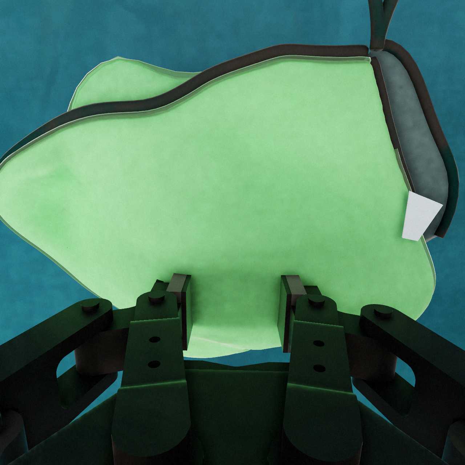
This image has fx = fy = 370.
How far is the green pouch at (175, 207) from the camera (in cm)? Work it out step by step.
Actual size ≈ 19.4 cm
Edge pixels: (26, 241), (449, 147)
Size in the image = √((449 - 26)² + (241 - 147)²) = 433 px
Distance = focal length · actual size / size in the image = 370 · 19.4 / 433 = 16.6 cm
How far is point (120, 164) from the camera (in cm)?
14.9
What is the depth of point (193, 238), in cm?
13.6
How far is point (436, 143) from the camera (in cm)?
15.6
